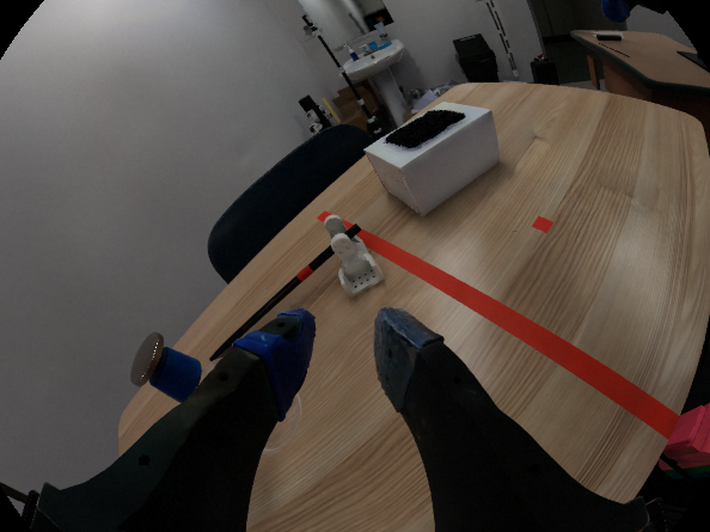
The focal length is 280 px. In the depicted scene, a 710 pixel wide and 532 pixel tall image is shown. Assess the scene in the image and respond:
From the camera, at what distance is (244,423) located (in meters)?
0.055

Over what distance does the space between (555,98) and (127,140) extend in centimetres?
125.4

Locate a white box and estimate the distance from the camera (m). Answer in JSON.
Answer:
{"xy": [404, 175], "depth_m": 0.307}

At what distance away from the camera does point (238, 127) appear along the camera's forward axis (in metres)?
1.233

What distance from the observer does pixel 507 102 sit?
0.443 m

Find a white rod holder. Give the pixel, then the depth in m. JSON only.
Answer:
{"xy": [352, 280], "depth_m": 0.335}

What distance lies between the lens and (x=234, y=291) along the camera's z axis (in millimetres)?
472

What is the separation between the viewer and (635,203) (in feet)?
0.647

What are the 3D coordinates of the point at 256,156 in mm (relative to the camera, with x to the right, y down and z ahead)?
(-508, -571, 1329)

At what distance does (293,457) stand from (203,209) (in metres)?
1.048

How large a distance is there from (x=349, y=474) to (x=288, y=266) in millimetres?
312

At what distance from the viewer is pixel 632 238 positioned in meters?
0.183

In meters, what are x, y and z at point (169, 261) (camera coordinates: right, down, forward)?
(-0.656, -0.020, 0.851)

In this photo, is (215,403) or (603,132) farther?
(603,132)

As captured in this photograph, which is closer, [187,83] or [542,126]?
[542,126]

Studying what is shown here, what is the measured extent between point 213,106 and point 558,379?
1509mm

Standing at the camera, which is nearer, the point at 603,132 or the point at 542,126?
the point at 603,132

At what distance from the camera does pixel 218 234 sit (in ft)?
1.733

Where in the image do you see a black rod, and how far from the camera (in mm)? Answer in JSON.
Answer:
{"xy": [316, 264], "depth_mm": 347}

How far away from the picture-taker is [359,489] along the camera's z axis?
18.1 cm
